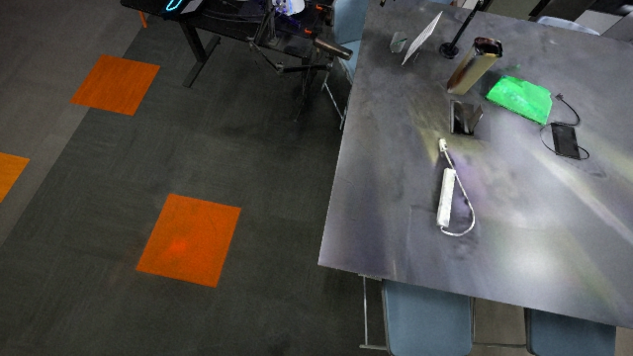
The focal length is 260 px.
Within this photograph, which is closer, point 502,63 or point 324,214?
point 502,63

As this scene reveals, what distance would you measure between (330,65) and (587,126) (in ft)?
4.94

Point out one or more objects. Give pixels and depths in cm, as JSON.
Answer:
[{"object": "clear glass", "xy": [395, 44], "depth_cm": 154.8}, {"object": "white power strip", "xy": [446, 208], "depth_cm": 122.8}, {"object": "black stand", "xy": [446, 49], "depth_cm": 160.7}, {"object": "green folded sheet", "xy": [520, 95], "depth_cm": 151.8}, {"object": "white sign", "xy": [415, 47], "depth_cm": 143.8}, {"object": "tall brown container", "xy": [470, 74], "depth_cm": 136.0}]

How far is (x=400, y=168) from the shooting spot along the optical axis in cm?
132.2

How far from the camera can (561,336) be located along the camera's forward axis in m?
1.43

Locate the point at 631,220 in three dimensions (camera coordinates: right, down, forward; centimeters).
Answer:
(154.6, 20.6, 129.4)

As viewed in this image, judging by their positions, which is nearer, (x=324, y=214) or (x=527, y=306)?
(x=527, y=306)

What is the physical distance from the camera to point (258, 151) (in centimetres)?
238.3

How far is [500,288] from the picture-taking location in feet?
3.75

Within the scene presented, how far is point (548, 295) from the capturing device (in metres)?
1.14

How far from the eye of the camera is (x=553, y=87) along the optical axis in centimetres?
157.3

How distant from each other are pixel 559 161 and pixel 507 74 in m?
0.59

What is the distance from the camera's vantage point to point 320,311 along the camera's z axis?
1947 millimetres

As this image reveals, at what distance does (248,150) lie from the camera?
2.38 metres

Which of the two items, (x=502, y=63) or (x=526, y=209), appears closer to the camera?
(x=526, y=209)

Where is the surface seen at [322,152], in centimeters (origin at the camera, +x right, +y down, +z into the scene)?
(5.9, -23.1, 241.7)

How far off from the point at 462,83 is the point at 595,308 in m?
1.19

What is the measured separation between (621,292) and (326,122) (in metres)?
2.13
